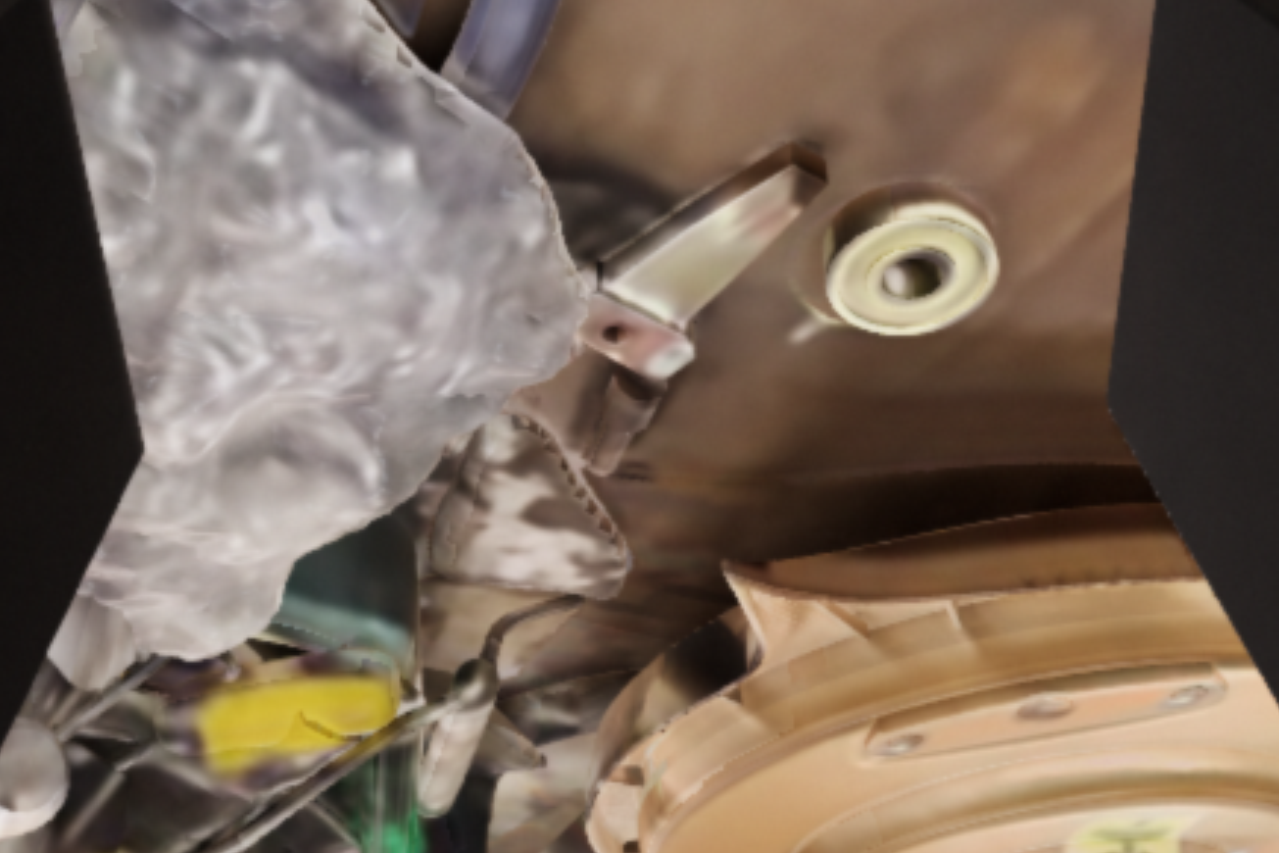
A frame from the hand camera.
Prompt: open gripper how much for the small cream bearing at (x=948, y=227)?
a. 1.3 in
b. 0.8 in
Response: a

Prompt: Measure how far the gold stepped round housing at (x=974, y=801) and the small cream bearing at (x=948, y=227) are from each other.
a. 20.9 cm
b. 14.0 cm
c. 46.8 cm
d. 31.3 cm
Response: b

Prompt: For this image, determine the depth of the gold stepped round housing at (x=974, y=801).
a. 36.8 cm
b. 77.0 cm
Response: a

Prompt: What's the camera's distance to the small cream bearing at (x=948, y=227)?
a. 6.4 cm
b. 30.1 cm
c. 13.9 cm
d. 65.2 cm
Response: b

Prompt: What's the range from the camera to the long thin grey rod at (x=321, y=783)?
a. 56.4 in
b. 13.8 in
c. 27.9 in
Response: b

